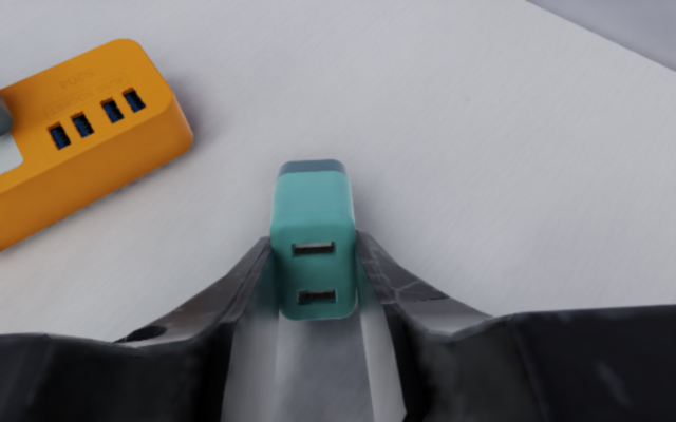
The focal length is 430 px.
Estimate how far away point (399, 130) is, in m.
0.212
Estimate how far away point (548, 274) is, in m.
0.182
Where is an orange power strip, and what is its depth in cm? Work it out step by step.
Location: (101, 144)
Edge pixels: (34, 75), (100, 198)
Size in pixels = sqrt((100 - 34)**2 + (198 - 75)**2) = 140 px
Actual size ~ 5.7 cm
Distance = focal length * actual size / size in pixels = 430 * 5.7 / 140 = 17.5 cm
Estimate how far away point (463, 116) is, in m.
0.217
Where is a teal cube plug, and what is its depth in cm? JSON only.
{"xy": [330, 270], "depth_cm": 13.5}
